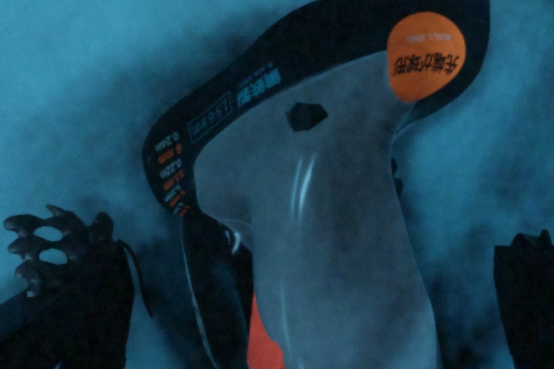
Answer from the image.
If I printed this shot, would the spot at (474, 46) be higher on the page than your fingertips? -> Yes.
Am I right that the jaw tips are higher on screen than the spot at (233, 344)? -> Yes.
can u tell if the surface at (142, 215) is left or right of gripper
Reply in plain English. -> Relative to the end effector, the surface at (142, 215) falls on the left.
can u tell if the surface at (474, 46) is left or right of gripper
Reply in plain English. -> Relative to the end effector, the surface at (474, 46) falls on the right.
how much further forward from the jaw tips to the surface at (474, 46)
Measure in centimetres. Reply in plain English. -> The fingertips would come level with the surface at (474, 46) after a forward move of 1.3 cm.
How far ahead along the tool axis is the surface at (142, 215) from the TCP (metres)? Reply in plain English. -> The forward offset of the surface at (142, 215) from the gripper's fingertips along the tool axis is 0.012 m.
